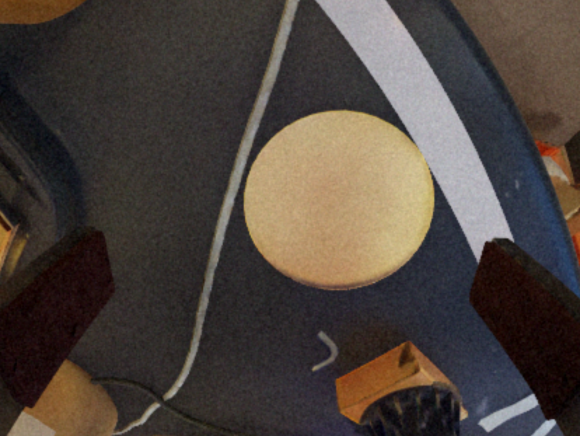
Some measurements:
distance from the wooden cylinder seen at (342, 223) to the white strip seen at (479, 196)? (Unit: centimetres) roughly 5.7 centimetres
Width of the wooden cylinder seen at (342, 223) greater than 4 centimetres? Yes
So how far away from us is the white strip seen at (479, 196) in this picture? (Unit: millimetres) 124 millimetres or so.
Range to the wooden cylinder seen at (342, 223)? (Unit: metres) The depth is 0.129 metres.
